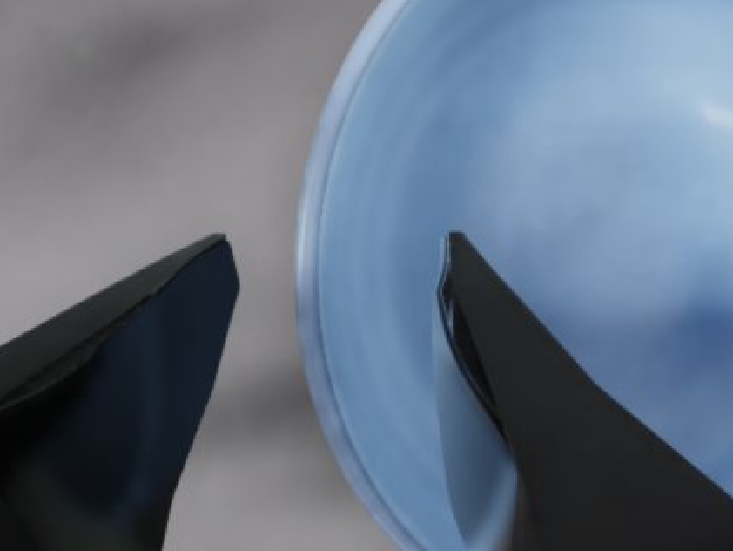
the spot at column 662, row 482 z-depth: 3 cm
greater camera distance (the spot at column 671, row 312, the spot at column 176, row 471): the spot at column 671, row 312
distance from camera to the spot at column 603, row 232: 13 cm
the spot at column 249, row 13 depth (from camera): 12 cm
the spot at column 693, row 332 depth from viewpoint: 13 cm
